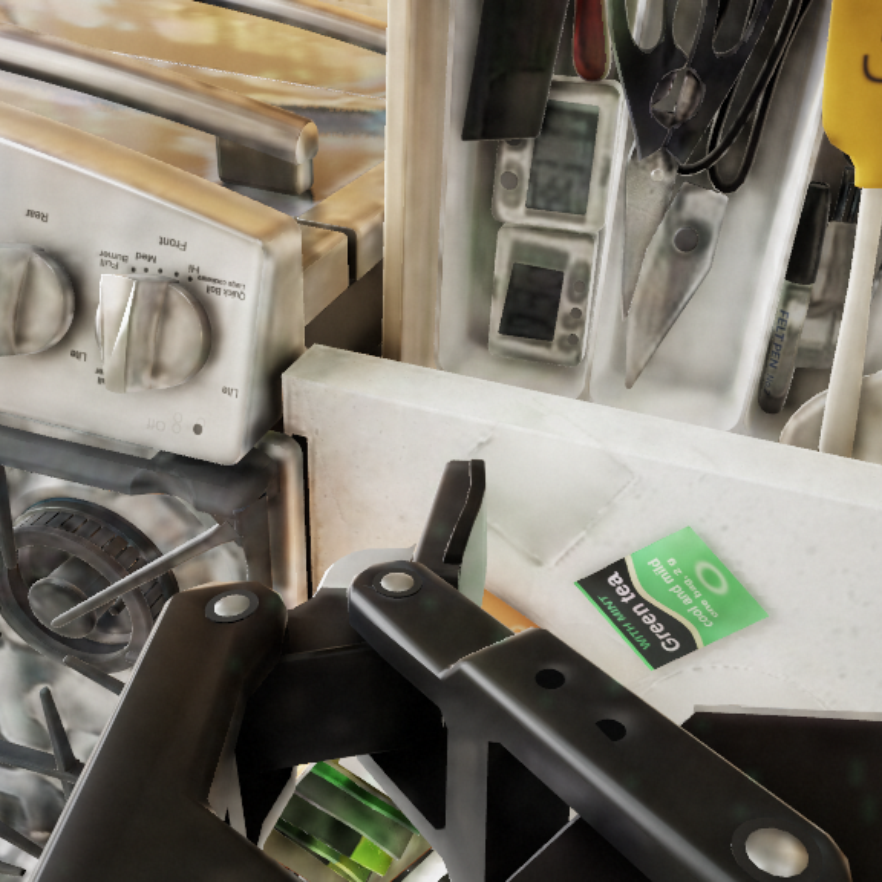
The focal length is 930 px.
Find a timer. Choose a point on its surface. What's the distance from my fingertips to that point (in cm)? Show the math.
Where the fingertips would meet: at (722, 488), depth ≈ 17.3 cm
Timer: at (555, 274), depth ≈ 54.4 cm
Ahead = object depth − fingertip depth = 54.4 − 17.3 = 37.1 cm
Right of the fingertips ≈ -3.0 cm
Down from the fingertips ≈ -10.6 cm
Straight-line distance = √(ahead² + right² + down²) = √(37.1² + (-3.0)² + (-10.6)²) = 38.7 cm
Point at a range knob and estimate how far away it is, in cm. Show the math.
Pixel: (153, 325)
Edge pixels: (95, 333), (211, 333)
Apparent size = 211 − 95 = 116 px
Real size ≈ 5.4 cm
Depth = focal length × real size / apparent size = 930 × 5.4 / 116 = 43.3 cm
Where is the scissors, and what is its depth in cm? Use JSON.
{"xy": [665, 245], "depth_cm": 49.5}
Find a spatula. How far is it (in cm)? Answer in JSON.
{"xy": [865, 88], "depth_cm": 43.0}
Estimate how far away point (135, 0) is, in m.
1.04
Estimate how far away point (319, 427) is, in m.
0.47
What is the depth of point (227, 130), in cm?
53.8
